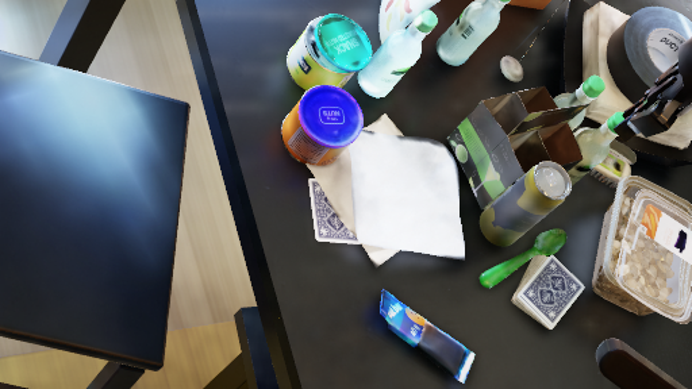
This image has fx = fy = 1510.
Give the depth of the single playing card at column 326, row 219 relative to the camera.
Roughly 1.90 metres from the viewpoint.
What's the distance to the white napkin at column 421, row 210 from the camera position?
Close to 1.96 metres.
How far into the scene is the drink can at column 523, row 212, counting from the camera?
That's 1.91 metres.
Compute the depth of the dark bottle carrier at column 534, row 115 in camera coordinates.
It's 1.90 metres away.
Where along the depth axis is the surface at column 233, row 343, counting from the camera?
Around 2.61 metres.
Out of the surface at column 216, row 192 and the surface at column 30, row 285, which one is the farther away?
My answer is the surface at column 216, row 192.
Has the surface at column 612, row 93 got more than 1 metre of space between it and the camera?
Yes
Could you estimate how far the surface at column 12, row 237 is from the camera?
2.01 metres, roughly.
